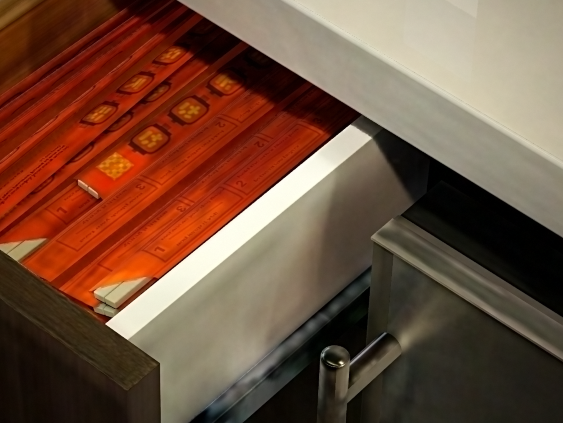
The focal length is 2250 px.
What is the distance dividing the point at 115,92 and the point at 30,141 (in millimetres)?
58

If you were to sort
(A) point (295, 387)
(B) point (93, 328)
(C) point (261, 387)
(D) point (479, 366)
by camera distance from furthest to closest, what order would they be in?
(A) point (295, 387)
(C) point (261, 387)
(D) point (479, 366)
(B) point (93, 328)

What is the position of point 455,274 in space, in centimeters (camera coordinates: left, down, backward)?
(-7.4, 2.7, -96.2)

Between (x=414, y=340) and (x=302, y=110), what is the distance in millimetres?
160

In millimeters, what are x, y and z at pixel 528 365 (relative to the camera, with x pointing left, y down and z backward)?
(-105, 65, -955)

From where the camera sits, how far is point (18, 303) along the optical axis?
36.44 inches

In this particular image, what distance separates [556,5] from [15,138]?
11.29 inches

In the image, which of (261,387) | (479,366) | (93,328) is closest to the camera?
(93,328)

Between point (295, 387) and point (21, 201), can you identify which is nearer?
point (21, 201)

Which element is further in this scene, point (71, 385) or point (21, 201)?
point (21, 201)

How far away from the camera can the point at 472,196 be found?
3.284 ft

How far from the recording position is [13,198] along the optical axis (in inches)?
42.24

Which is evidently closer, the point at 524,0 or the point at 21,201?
the point at 524,0

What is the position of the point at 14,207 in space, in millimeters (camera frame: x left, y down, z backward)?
(127, -2, -1072)

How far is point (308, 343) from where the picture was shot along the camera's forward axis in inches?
41.94

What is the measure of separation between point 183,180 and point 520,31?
20.0 centimetres

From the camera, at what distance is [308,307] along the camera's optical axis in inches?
42.02

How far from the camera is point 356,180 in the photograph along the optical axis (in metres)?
1.038

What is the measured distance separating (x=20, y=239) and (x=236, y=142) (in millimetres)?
122

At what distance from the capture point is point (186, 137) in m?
1.108

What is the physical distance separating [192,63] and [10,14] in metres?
0.097

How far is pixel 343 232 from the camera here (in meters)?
1.055

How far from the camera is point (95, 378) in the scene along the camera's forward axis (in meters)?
0.908
